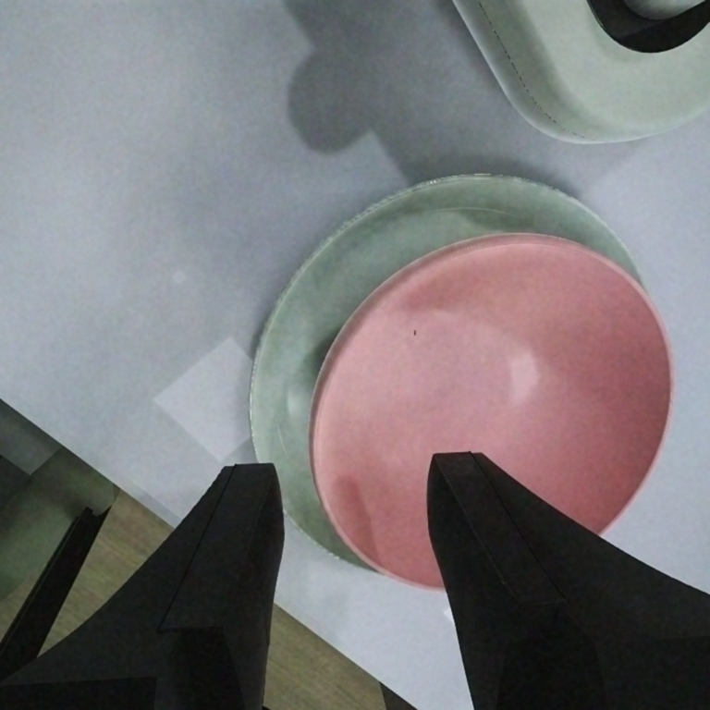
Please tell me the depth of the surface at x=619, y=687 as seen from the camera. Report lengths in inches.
2.1
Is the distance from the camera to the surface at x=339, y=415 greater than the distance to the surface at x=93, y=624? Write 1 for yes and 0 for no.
1
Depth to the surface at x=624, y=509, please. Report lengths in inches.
7.2
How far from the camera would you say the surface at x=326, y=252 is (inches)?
7.3
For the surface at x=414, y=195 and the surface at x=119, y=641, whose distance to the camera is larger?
surface at x=414, y=195
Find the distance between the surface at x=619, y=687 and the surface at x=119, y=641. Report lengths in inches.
2.3
